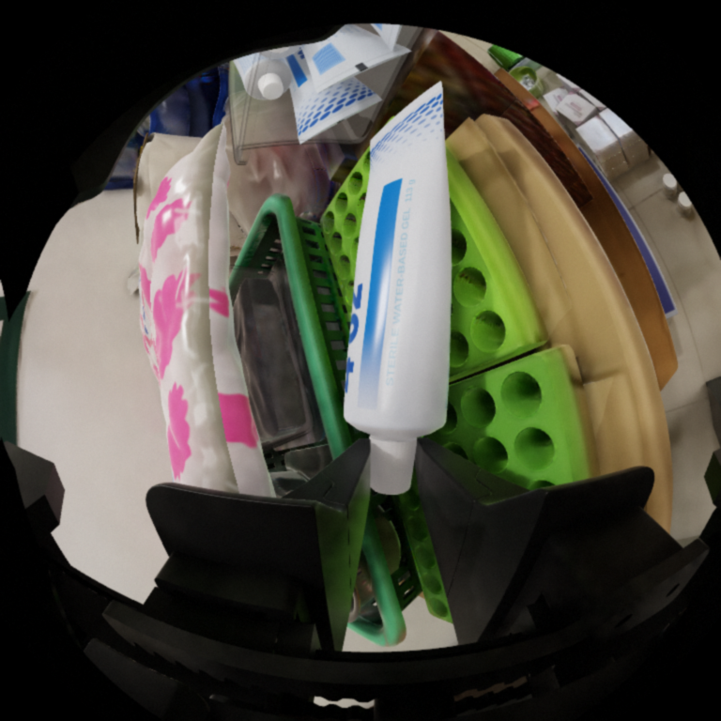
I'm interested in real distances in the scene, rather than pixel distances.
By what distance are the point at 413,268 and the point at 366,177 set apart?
98 millimetres

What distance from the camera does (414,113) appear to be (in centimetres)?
10.3

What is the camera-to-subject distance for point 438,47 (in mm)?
93

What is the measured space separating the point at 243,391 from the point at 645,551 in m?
0.12

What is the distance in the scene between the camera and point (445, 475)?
0.07 metres

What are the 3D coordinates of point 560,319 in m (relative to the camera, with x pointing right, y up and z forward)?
(0.086, 0.018, 0.110)

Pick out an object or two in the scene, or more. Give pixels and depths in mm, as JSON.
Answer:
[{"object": "white tube", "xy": [376, 383], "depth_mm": 92}]

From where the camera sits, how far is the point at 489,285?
0.343ft

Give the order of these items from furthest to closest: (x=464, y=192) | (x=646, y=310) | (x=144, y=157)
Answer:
(x=646, y=310) → (x=144, y=157) → (x=464, y=192)

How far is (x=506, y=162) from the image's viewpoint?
0.392 feet

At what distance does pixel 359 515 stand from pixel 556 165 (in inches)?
12.45

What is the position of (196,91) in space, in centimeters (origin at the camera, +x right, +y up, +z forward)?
(-21.0, 34.5, 24.0)

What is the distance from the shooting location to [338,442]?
140mm

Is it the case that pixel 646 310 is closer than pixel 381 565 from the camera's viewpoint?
No

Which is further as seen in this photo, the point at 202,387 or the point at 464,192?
the point at 464,192

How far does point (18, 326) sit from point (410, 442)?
1.477ft

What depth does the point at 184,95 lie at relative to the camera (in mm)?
227

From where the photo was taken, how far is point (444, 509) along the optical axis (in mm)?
72
